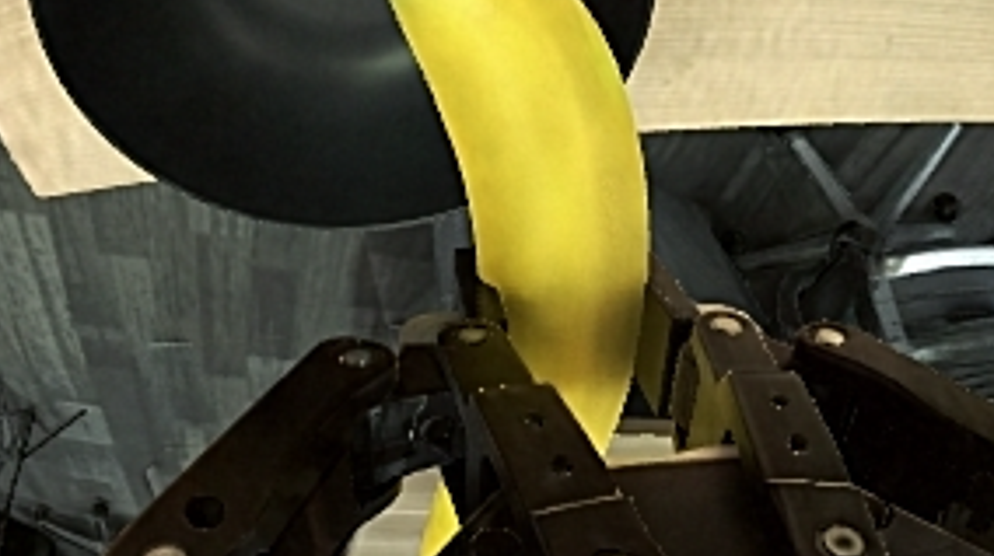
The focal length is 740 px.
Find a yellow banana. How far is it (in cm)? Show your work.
Pixel: (554, 243)
Opposite edges: (458, 164), (622, 78)
Apparent size = √((622 - 458)² + (164 - 78)²) = 185 px
Actual size ≈ 3.4 cm
Depth = focal length · actual size / apparent size = 740 · 3.4 / 185 = 13.6 cm
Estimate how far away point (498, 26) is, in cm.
11.4
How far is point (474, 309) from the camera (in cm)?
13.2
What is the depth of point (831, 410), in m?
0.12
